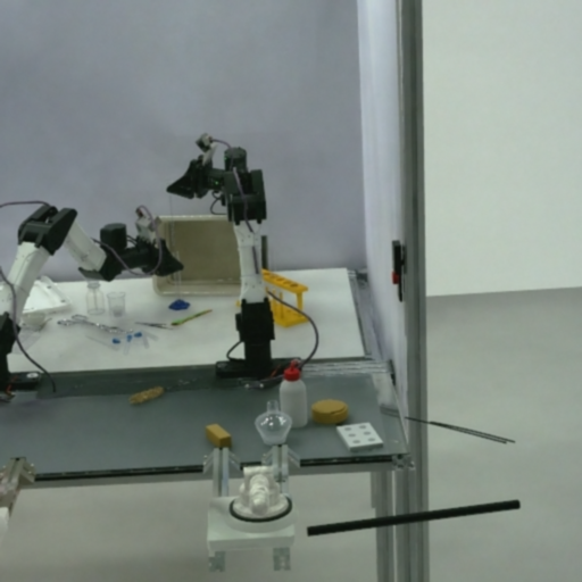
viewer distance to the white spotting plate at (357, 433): 3.2 m.
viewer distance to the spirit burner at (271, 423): 3.2 m.
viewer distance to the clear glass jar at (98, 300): 4.0 m.
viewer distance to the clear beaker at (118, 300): 4.0 m.
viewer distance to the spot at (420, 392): 3.3 m.
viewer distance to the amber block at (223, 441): 3.2 m.
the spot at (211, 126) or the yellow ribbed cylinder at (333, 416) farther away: The spot at (211, 126).
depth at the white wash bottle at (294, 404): 3.2 m.
